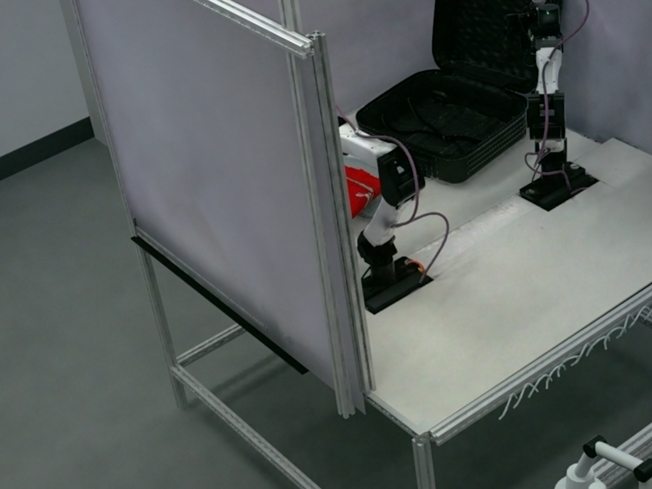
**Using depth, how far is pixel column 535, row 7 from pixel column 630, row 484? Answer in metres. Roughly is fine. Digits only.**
1.4

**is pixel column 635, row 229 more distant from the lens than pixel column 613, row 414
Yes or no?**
No

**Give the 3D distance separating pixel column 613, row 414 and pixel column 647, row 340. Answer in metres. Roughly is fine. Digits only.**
0.4

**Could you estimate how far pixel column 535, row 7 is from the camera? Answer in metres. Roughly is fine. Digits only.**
3.9

